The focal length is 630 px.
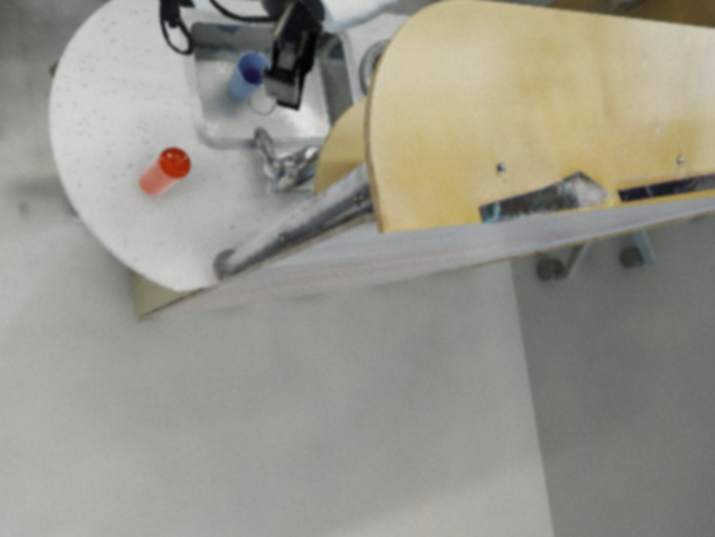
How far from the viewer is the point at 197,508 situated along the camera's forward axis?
1.271 meters

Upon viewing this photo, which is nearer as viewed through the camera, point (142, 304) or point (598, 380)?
point (142, 304)

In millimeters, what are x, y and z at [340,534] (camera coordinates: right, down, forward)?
(-37, 593, 1408)

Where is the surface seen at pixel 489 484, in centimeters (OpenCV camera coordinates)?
(34.1, 55.8, 162.0)

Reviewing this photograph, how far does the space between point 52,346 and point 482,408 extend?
103.5 cm

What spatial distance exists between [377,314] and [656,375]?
1.038m

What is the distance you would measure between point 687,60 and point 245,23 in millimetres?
549

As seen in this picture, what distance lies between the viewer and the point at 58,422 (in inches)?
46.34

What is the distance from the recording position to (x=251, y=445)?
4.402 ft

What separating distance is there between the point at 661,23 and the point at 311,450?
1.103 meters

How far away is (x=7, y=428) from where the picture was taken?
1137mm

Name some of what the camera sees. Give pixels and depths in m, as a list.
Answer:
- red squeeze bottle (167, 169): 0.681 m
- faucet handle (273, 169): 0.785 m

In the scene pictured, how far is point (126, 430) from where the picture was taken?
4.034ft

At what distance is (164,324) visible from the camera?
1292mm

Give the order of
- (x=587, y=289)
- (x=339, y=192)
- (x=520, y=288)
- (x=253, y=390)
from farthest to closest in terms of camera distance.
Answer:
(x=587, y=289), (x=520, y=288), (x=253, y=390), (x=339, y=192)

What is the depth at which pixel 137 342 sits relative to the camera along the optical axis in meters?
1.263

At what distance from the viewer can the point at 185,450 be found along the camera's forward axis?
4.189 ft
